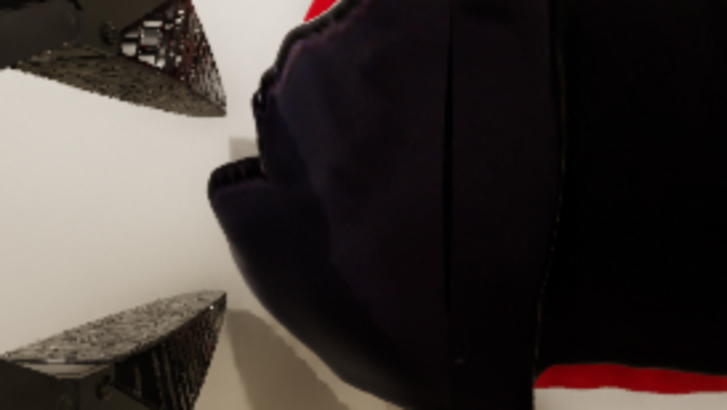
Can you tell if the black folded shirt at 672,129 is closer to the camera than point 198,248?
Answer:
Yes.
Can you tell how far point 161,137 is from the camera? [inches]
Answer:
8.1in.
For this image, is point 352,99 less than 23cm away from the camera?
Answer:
Yes.
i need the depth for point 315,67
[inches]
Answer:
6.0in.
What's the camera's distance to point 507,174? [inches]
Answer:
5.1in.
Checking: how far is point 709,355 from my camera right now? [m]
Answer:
0.150m.
